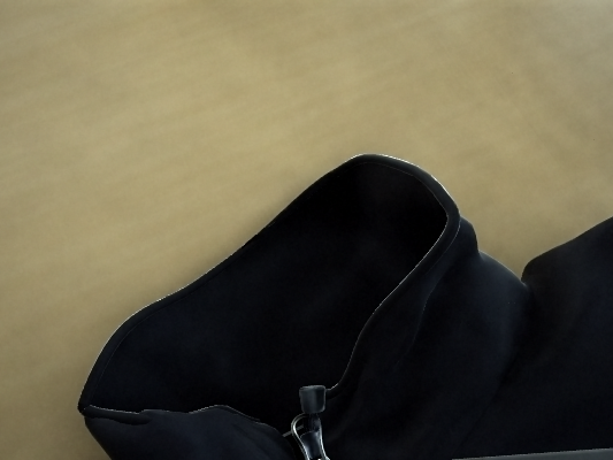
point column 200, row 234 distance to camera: 27.7 cm
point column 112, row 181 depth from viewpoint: 28.8 cm
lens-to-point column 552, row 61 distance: 34.0 cm
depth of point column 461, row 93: 32.6 cm
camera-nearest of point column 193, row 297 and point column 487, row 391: Point column 487, row 391
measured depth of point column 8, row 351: 24.6 cm
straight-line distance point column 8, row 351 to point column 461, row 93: 25.9 cm
